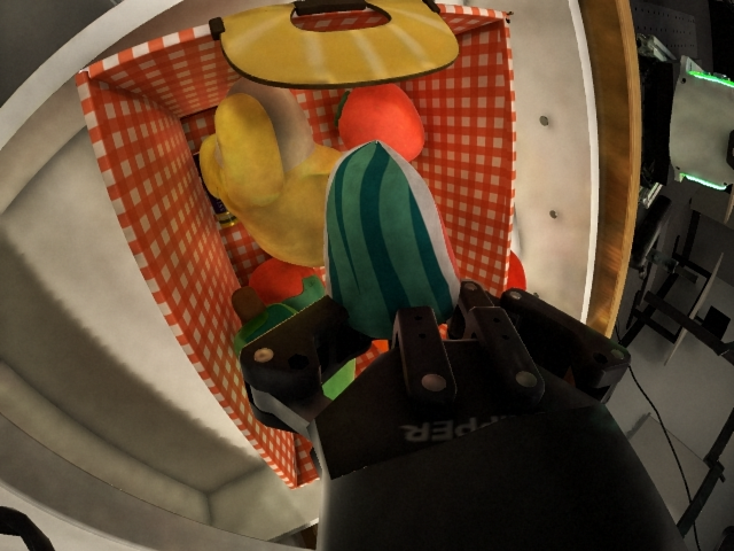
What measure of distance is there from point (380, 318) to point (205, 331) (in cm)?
8.5

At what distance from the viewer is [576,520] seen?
0.086ft

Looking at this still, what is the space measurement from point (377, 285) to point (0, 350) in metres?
0.321

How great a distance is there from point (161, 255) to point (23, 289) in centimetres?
17.8

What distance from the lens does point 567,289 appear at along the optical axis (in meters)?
0.306

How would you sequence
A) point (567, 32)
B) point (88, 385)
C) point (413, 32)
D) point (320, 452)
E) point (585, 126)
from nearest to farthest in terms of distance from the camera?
point (320, 452) → point (413, 32) → point (567, 32) → point (585, 126) → point (88, 385)

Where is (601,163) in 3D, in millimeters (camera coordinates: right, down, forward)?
(177, -84, 199)

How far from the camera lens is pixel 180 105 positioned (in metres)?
0.136

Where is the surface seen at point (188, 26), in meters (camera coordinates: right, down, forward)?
(-0.079, -0.110, 0.104)

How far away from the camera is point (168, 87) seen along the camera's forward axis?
0.107 metres

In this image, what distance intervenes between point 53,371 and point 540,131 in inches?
17.71

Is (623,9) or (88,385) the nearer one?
(623,9)

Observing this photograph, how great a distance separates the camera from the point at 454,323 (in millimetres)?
134

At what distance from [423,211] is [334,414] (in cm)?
5.7

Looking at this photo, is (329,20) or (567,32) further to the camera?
(567,32)

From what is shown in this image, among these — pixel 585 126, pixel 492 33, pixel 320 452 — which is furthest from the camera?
pixel 585 126

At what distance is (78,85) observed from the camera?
0.063 metres

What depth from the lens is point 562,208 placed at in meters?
0.253

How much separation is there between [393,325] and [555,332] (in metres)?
0.060

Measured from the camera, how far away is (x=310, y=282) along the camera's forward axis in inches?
7.84

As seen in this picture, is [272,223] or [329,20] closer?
[329,20]

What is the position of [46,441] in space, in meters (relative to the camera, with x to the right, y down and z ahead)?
(-0.270, 0.140, 0.162)

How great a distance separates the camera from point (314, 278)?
0.203 m
